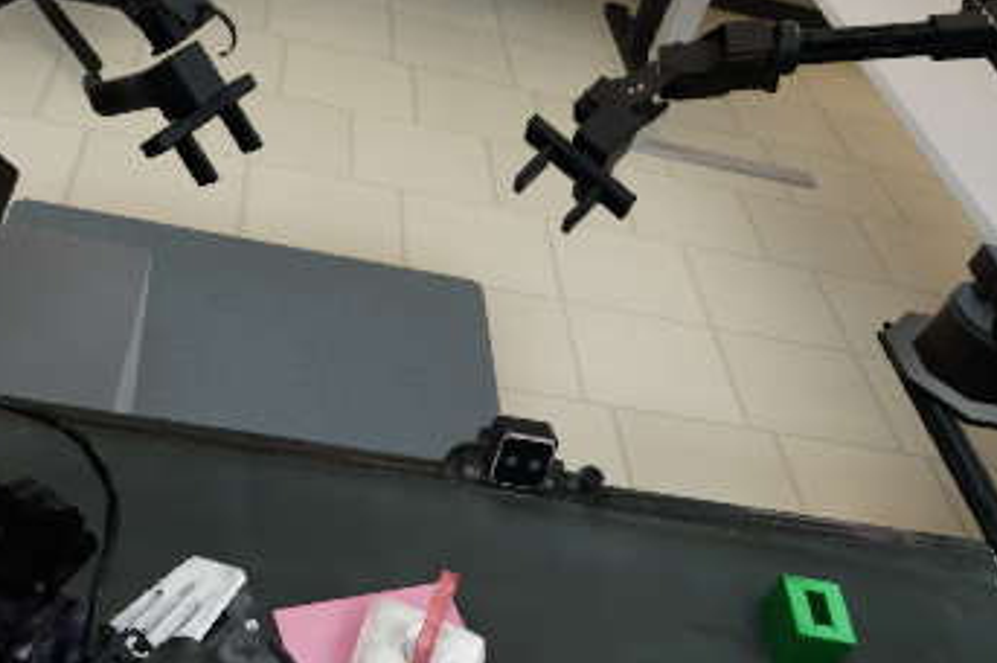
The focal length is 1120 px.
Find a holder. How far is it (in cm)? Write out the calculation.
Position in the image: (809, 615)
Edge pixels: (765, 633), (848, 613)
Size in pixels = sqrt((848 - 765)^2 + (633 - 613)^2) = 85 px
True size ≈ 5.7 cm
Distance = focal length * true size / size in pixels = 1120 * 5.7 / 85 = 75.1 cm
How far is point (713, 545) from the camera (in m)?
0.841
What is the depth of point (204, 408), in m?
1.881
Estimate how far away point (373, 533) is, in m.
0.767
